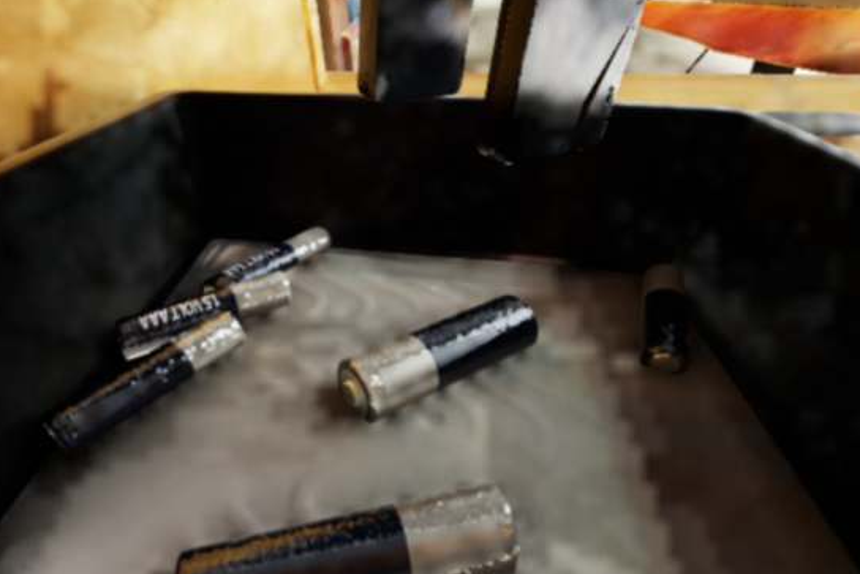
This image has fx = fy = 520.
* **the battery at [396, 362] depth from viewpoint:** 105mm
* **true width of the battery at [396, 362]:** 13mm
